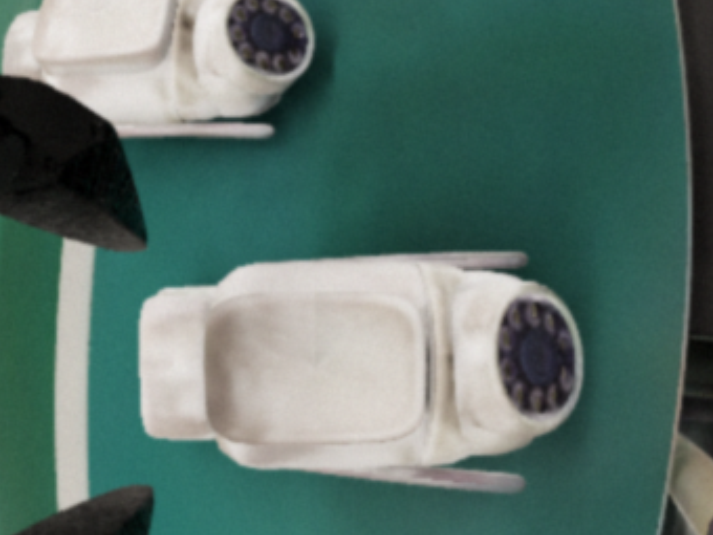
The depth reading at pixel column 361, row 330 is 188 millimetres.
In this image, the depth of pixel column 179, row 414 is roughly 198 millimetres.
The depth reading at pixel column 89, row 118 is 137 millimetres.
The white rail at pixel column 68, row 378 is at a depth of 385 millimetres.
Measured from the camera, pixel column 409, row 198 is 296 millimetres away.
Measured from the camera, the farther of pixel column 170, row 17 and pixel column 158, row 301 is pixel column 170, row 17.
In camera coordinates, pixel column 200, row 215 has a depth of 350 millimetres.
